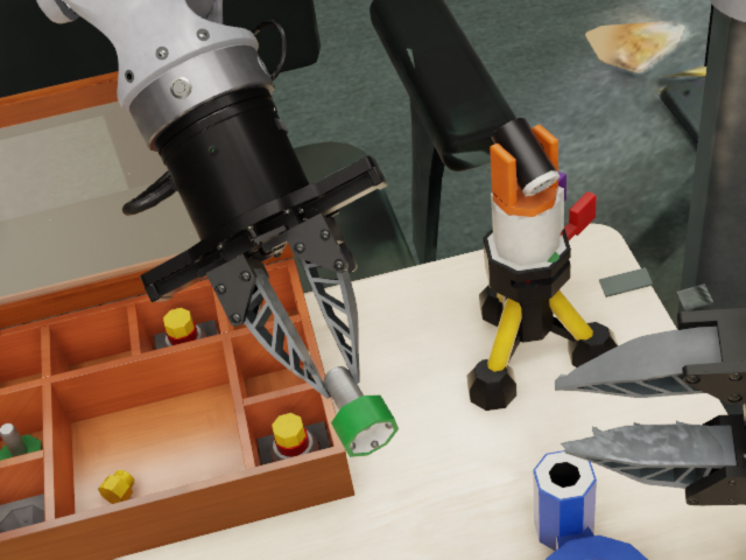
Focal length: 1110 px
[request] Report the depth value at the green octagonal socket at (371, 424). Use cm. A rough figure will do.
[reply] 57 cm
[request] Set the gripper width for the yellow octagonal block at (286, 424): how wide is it (cm)? A rough figure will do.
[reply] 2 cm
[request] Estimate the actual length of the forked cylinder. Use cm. A rough figure will do.
[reply] 10 cm
